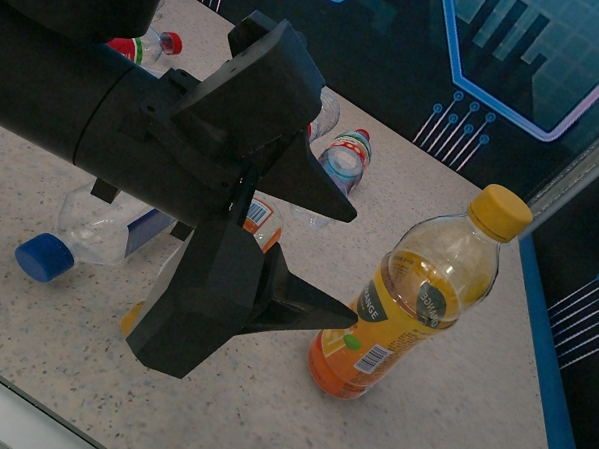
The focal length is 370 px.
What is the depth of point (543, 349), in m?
0.518
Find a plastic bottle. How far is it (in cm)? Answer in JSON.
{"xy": [446, 263], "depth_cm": 20.2}
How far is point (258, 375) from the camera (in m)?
0.283
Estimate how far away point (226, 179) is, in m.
0.163
